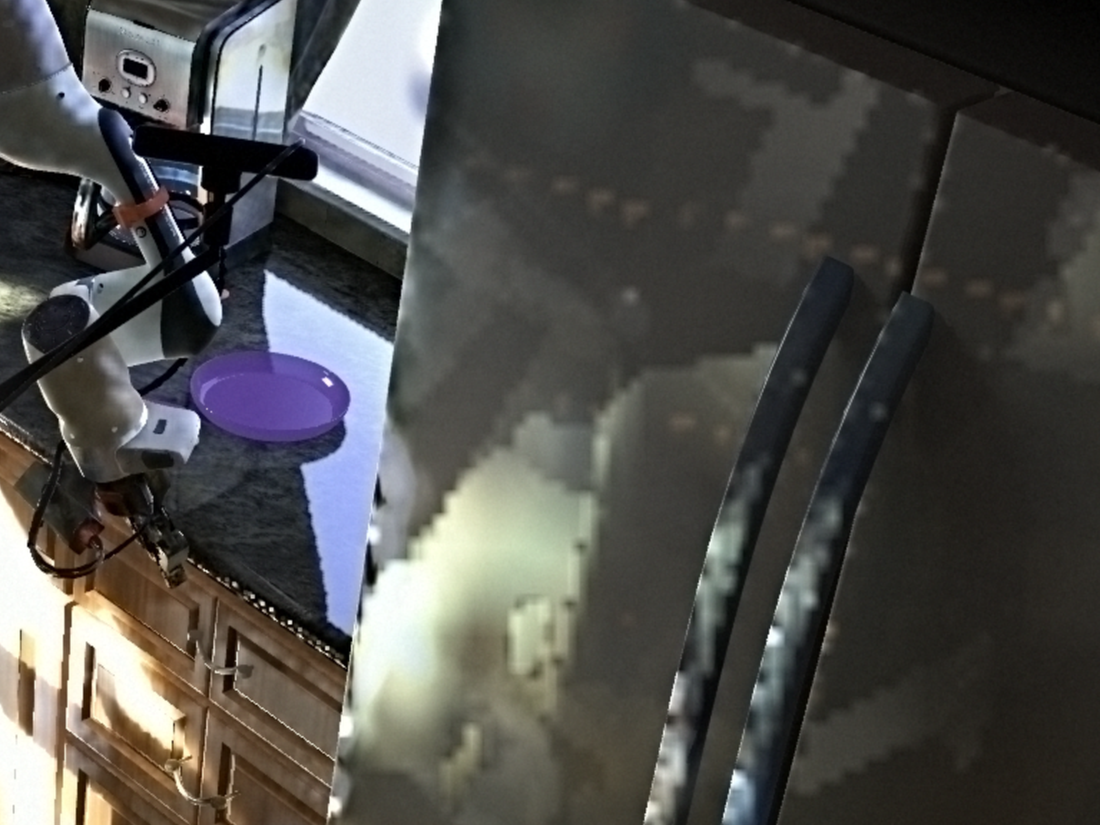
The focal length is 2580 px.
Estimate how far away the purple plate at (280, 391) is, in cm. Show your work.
Real size ≈ 18.3 cm
Opposite edges: (192, 396), (350, 396)
Size in the image = 350 - 192 = 158 px
Depth = focal length × real size / size in the image = 2580 × 18.3 / 158 = 298.8 cm
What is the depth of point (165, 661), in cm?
285.8
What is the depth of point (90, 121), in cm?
248.8
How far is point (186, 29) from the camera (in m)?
3.050
